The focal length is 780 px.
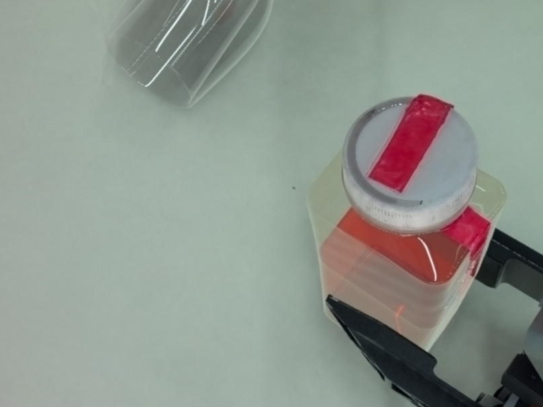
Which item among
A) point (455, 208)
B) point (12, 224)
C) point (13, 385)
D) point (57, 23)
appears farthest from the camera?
point (57, 23)

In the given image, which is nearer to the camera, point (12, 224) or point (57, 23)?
point (12, 224)

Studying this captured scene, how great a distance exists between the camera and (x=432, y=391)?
29.8cm

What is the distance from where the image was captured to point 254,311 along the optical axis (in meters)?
0.38

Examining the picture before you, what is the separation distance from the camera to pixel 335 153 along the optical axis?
0.41m

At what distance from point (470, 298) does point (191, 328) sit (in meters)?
0.14

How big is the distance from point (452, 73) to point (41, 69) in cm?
23.2

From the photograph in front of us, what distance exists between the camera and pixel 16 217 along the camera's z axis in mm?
414

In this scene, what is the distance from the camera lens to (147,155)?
1.383 feet

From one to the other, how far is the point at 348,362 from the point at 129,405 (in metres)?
0.11

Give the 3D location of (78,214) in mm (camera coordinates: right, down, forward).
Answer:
(-102, 6, 412)

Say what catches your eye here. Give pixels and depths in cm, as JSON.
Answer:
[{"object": "clear wine glass", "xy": [213, 24], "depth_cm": 38.2}, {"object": "white bottle cap", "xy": [397, 142], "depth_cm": 22.7}]

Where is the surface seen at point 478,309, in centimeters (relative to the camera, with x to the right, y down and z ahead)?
(9.8, 5.0, 37.3)

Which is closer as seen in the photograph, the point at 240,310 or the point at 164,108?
the point at 240,310

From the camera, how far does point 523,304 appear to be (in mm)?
372

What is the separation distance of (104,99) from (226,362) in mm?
166

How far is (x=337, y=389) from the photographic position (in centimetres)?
36.4

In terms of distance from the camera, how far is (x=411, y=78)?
0.42 m
